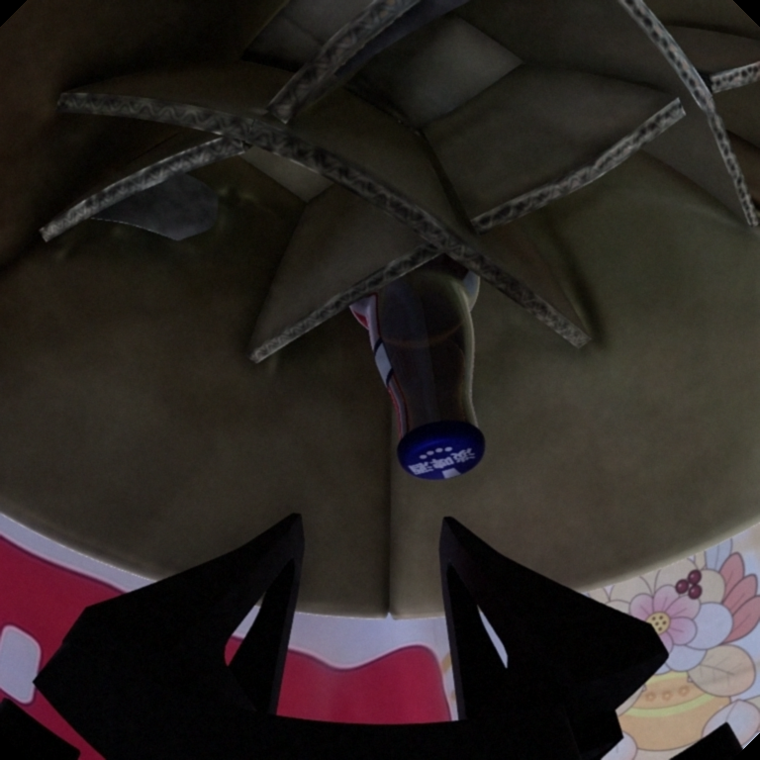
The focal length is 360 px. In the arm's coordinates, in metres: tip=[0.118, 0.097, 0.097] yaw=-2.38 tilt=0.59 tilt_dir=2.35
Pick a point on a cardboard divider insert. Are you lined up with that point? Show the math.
Cardboard divider insert: at (483, 64)
Where the gripper would land: (374, 348)
Gap right in the picture ≈ 0.069 m
Gap up in the picture ≈ 0.122 m
Picture right, in the arm's axes = (cos(yaw), sin(yaw)) = (cos(-2.38), sin(-2.38)) = (-0.724, -0.690)
Picture up, in the arm's axes = (-sin(yaw), cos(yaw)) = (0.690, -0.724)
Move = gap right × picture right + gap up × picture up = 0.069 × (-0.724, -0.690) + 0.122 × (0.690, -0.724) = (0.034, -0.136) m
New position = tip + move = (0.118, 0.097) + (0.034, -0.136) = (0.152, -0.039) m
Length of the move = √(0.034² + (-0.136)²) = 0.140 m
Lined up (within 0.02 m)? 0.140 ≥ 0.02, so no
